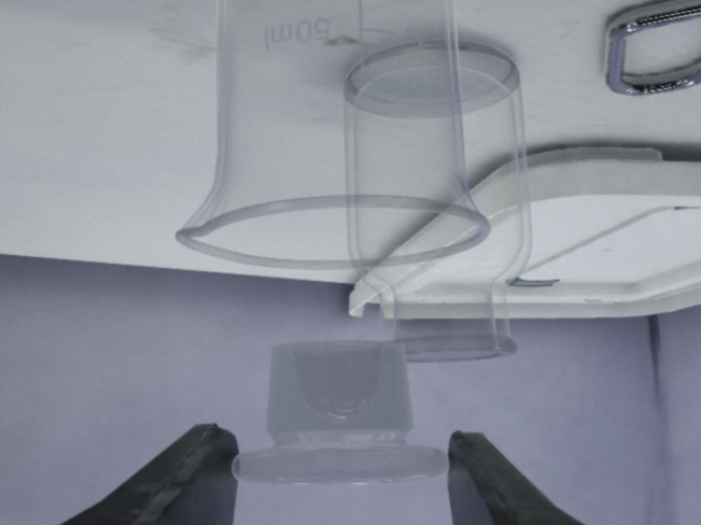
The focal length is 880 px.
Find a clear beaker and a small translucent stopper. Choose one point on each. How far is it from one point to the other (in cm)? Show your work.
Clear beaker: pixel (317, 152), depth: about 13.0 cm
Small translucent stopper: pixel (364, 396), depth: about 13.8 cm
Difference in the image plane: about 3.8 cm
Depth difference = 13.8 - 13.0 = 0.8 cm
Distance = sqrt(difference in the image plane^2 + depth difference^2) = sqrt(3.8^2 + 0.8^2) = 3.9 cm
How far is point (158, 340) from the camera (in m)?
0.484
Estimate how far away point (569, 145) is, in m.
0.299
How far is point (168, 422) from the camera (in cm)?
47.9
